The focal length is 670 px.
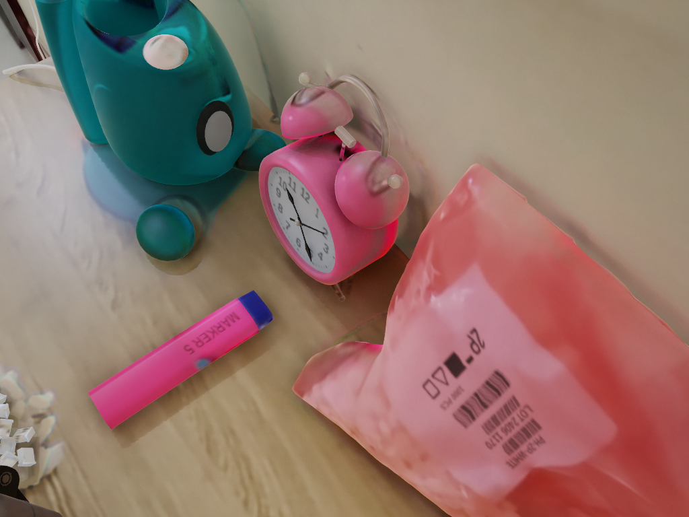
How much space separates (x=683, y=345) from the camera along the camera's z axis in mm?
241

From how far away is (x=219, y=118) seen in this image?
0.412 m

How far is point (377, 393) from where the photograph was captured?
344 mm

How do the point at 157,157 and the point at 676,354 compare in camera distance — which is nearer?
the point at 676,354

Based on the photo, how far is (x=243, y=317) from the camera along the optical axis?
1.305 ft

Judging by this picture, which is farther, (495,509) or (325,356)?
(325,356)

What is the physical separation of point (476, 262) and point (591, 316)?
53 millimetres

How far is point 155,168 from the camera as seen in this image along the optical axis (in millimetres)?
438

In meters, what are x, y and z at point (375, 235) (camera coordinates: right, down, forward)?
(0.017, -0.013, 0.368)

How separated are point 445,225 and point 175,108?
0.629 feet

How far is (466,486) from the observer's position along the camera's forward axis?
31.9cm

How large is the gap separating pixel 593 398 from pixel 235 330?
211 mm

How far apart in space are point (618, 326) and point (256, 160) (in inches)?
11.04

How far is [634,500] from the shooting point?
260 millimetres

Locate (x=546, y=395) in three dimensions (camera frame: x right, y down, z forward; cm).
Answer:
(8.1, 5.5, 26.9)

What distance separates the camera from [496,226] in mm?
278

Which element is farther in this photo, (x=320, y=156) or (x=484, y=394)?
(x=320, y=156)
